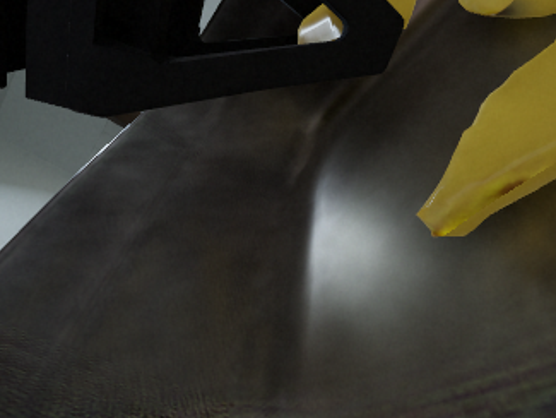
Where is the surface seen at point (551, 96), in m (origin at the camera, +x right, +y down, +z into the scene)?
(0.050, -0.021, 0.064)

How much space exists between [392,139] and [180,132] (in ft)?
0.36

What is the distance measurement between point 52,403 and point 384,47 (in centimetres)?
12.2

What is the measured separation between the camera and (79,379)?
9.0 cm

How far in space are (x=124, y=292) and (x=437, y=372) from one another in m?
0.09

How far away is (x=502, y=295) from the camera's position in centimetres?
7.4

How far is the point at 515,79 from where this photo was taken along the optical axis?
0.236 ft

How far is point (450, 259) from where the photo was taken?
89 millimetres

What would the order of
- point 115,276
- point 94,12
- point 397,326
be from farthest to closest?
point 115,276, point 397,326, point 94,12

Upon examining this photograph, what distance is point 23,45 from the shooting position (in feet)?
0.26

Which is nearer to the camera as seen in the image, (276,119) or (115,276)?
(115,276)

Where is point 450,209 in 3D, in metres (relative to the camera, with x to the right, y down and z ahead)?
(0.036, -0.001, 0.074)

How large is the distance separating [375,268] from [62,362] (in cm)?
9.2

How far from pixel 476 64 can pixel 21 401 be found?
169 mm

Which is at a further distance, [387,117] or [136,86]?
[387,117]

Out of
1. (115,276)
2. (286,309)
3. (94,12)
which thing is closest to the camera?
(94,12)

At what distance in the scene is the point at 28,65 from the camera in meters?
0.06

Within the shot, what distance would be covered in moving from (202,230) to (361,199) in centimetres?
6.7

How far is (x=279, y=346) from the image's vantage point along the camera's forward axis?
4.78 inches

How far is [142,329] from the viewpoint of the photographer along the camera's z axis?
10.6cm

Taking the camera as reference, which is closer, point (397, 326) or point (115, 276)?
point (397, 326)

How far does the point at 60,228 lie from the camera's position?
111 mm

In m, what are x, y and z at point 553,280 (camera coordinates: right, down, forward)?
(0.050, 0.012, 0.068)
